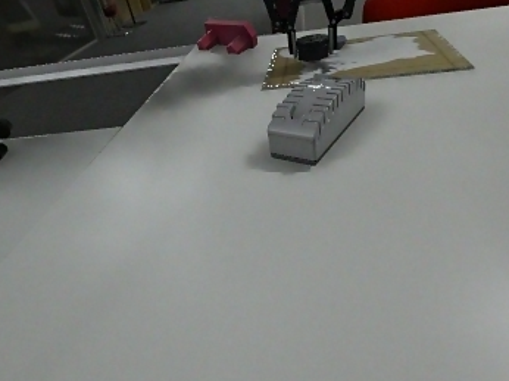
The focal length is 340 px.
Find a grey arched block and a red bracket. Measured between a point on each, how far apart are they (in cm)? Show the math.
Grey arched block: pixel (305, 119), depth ~ 32.0 cm
Red bracket: pixel (243, 36), depth ~ 66.4 cm
Offset across the image ~ 29.3 cm
Depth offset = 66.4 - 32.0 = 34.4 cm
Total distance = sqrt(offset across the image**2 + depth offset**2) = sqrt(29.3**2 + 34.4**2) = 45.2 cm
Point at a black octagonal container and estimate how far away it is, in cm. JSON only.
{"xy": [314, 52], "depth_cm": 51.6}
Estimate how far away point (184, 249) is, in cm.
27.1
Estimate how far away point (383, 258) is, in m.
0.237
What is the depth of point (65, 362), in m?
0.209
